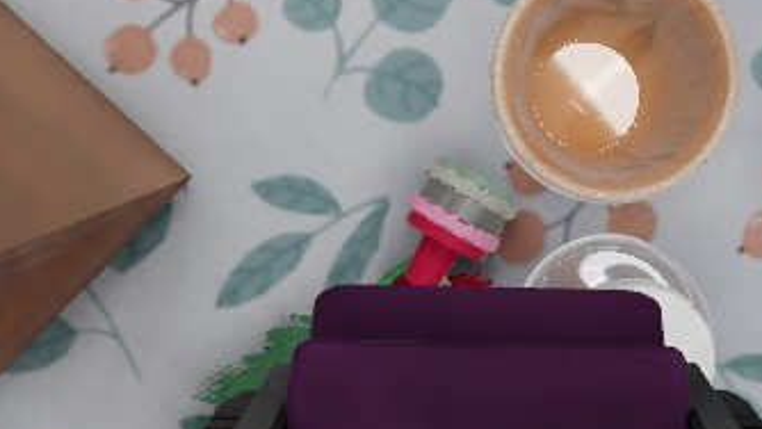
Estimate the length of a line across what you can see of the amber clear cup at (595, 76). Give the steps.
Real size ≈ 8.0 cm
Endpoints: (488, 76), (741, 76)
Size in pixels = 741 - 488 = 253 px
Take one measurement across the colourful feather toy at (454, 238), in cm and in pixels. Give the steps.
Real size ≈ 3.3 cm
Endpoints: (406, 219), (487, 252)
Size in pixels = √((487 - 406)² + (252 - 219)²) = 87 px
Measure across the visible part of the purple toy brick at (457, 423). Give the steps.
Real size ≈ 5.7 cm
Endpoints: (287, 421), (686, 426)
Size in pixels = √((686 - 287)² + (426 - 421)²) = 399 px
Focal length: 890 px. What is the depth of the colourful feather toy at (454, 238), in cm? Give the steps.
Depth = focal length · real size / size in pixels = 890 · 3.3 / 87 = 33.8 cm
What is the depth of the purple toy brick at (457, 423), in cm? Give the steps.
Depth = focal length · real size / size in pixels = 890 · 5.7 / 399 = 12.7 cm
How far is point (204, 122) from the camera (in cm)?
35.4
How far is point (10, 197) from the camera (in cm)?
24.5
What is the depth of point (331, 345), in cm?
13.4
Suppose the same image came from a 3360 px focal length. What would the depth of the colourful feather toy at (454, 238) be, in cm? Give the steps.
Depth = focal length · real size / size in pixels = 3360 · 3.3 / 87 = 127.4 cm
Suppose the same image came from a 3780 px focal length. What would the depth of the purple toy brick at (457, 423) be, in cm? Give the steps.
Depth = focal length · real size / size in pixels = 3780 · 5.7 / 399 = 54.0 cm
